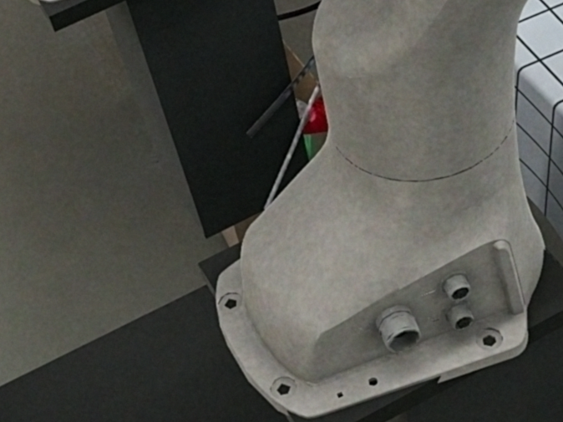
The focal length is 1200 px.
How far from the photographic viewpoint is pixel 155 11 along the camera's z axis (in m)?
1.117

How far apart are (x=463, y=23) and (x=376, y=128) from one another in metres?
0.092

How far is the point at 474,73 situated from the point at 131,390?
0.949m

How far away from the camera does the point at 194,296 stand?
1557mm

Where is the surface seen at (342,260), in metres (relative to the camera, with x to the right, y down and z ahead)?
(0.036, 0.029, 0.711)

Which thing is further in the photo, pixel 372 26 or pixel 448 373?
pixel 448 373

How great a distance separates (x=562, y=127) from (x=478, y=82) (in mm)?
299

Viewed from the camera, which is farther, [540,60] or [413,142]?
[540,60]

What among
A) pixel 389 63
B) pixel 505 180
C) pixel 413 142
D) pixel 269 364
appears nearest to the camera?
pixel 389 63

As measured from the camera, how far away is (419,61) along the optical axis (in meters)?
0.601

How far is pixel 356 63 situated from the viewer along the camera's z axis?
0.622 metres

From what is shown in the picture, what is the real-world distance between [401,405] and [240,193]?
0.612 metres

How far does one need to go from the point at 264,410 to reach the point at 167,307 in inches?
8.34

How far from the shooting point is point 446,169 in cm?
66.8

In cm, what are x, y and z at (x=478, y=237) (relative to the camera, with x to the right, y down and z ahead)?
(11.6, 1.6, 70.5)

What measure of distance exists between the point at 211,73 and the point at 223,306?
0.440 metres

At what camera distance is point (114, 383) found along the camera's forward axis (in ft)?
4.881

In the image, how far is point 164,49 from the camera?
115.1 cm

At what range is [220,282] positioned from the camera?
821 millimetres

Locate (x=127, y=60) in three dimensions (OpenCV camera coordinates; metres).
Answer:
(-0.165, -0.161, 1.278)

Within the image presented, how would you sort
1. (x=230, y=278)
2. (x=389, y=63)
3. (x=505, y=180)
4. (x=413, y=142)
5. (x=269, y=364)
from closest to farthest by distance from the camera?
(x=389, y=63) < (x=413, y=142) < (x=505, y=180) < (x=269, y=364) < (x=230, y=278)

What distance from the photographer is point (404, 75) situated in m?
0.612

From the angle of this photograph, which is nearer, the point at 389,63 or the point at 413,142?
the point at 389,63
